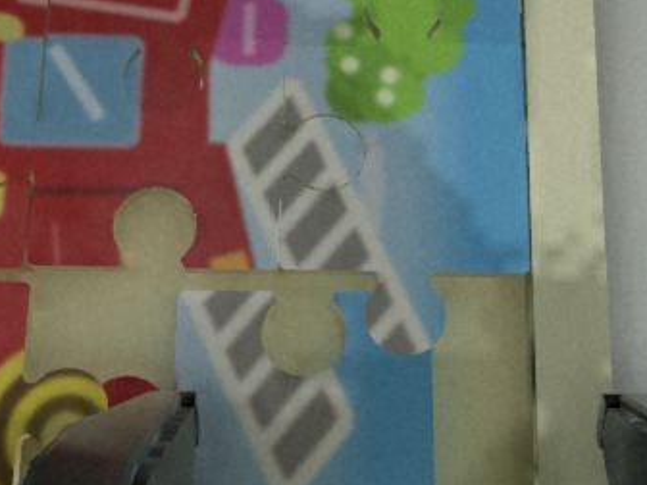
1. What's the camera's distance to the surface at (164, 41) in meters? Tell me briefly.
Looks like 0.139 m.
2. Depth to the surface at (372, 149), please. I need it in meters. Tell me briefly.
Roughly 0.135 m from the viewpoint.
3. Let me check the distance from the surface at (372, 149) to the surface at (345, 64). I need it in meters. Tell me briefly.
Just about 0.012 m.
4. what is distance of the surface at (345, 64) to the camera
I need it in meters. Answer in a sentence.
It's about 0.138 m away.
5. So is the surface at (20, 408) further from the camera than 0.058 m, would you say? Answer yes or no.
yes
